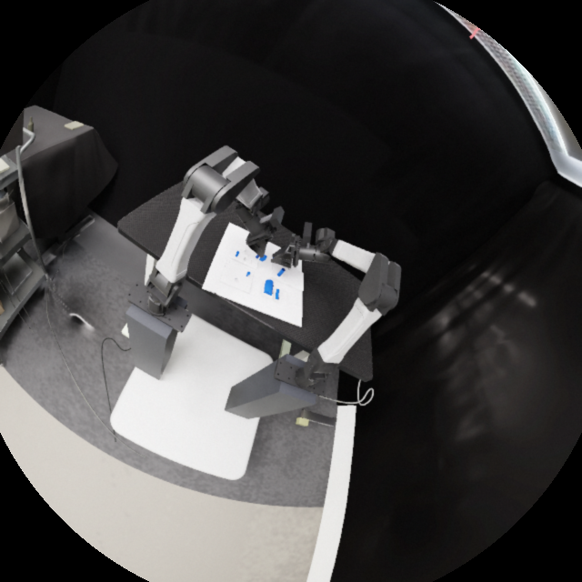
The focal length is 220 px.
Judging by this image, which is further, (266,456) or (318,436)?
(318,436)

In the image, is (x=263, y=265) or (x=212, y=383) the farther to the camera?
(x=212, y=383)

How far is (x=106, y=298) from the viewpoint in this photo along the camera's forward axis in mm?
1191

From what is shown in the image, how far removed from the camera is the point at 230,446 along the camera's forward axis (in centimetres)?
89.8

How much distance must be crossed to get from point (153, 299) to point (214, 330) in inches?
30.41

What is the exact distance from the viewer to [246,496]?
98.1 cm

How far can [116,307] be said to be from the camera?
121.2 centimetres

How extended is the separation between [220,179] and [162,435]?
41.60 inches

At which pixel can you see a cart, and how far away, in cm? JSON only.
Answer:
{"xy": [40, 275], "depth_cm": 75.5}

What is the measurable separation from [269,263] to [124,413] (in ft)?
3.183

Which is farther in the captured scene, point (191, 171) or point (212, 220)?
point (212, 220)

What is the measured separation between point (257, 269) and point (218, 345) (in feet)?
1.928

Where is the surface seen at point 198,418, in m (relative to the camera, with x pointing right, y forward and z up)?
(-0.450, 0.900, -0.623)

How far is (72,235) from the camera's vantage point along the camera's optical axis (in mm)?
1145

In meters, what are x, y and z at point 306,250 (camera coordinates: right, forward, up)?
(0.051, 0.750, 0.138)

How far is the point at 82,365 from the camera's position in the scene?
0.878m

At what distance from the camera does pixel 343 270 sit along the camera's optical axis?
125.9 centimetres

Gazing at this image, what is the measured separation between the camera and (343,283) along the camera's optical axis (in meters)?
1.179
